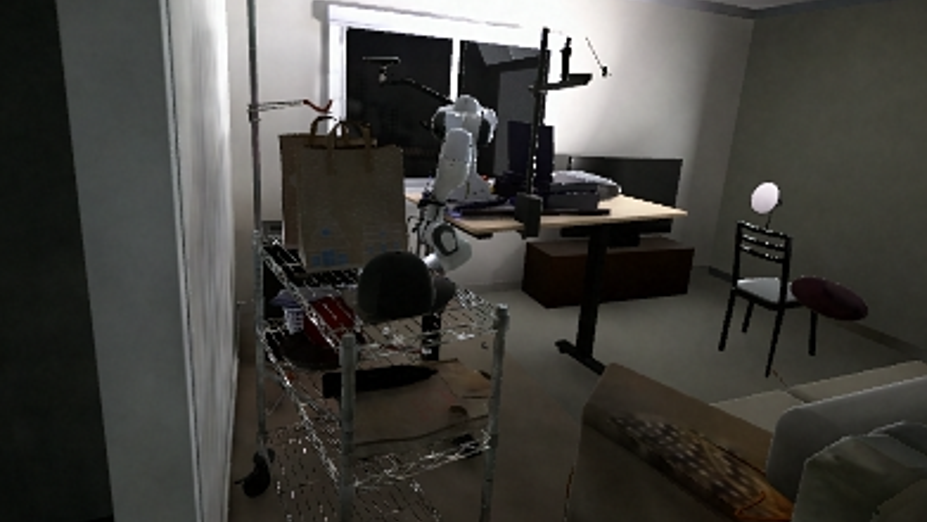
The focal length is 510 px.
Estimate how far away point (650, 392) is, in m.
1.590
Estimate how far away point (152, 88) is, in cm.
80.6
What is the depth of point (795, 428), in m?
1.169
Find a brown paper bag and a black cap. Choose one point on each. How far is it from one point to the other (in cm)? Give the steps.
Brown paper bag: at (352, 195), depth ≈ 143.6 cm
Black cap: at (385, 274), depth ≈ 107.3 cm
Gap in the image plane ≈ 23.5 cm
Depth gap = 143.6 - 107.3 = 36.3 cm
Straight-line distance = sqrt(gap in the image plane^2 + depth gap^2) = sqrt(23.5^2 + 36.3^2) = 43.2 cm
